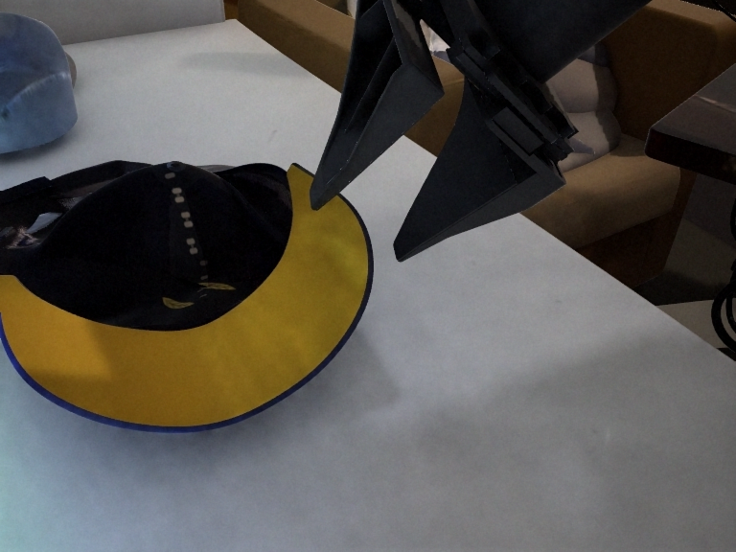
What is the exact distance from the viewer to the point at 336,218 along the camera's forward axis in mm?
333

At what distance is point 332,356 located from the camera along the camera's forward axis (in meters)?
0.28

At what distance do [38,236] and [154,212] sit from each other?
0.09 metres

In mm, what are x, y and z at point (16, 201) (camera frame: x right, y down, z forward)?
(-222, -47, 423)

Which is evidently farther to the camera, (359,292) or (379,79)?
(359,292)

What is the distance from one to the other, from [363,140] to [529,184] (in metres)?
0.08

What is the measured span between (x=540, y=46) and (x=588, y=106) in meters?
1.14

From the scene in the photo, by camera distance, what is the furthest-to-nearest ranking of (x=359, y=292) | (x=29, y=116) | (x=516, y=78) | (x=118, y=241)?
(x=29, y=116)
(x=118, y=241)
(x=359, y=292)
(x=516, y=78)

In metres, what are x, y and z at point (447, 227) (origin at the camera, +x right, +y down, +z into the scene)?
(0.037, -0.023, 0.316)

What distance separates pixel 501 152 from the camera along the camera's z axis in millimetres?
313

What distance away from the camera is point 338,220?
33.1 cm

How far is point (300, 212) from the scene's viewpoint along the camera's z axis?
360 mm

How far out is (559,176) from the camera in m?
0.30

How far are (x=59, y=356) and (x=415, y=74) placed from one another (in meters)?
0.19

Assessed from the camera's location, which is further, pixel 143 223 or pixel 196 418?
pixel 143 223

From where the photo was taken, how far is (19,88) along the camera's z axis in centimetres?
50.6

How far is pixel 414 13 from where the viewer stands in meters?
0.28

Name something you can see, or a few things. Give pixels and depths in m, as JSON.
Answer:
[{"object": "black cap", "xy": [202, 324], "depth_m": 0.329}]
